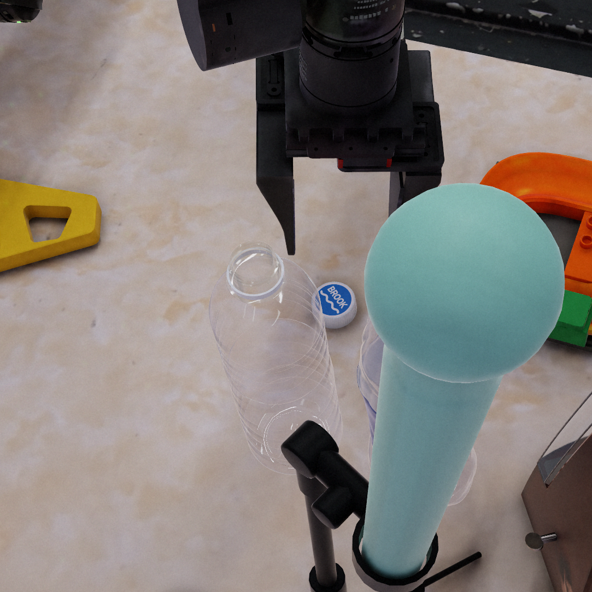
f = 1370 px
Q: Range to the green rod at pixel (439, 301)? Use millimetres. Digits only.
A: 307
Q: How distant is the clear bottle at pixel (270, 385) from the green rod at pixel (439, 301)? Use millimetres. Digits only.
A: 461
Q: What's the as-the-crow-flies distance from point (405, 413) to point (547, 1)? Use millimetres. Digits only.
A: 751
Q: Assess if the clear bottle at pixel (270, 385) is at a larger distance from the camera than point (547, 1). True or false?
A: false
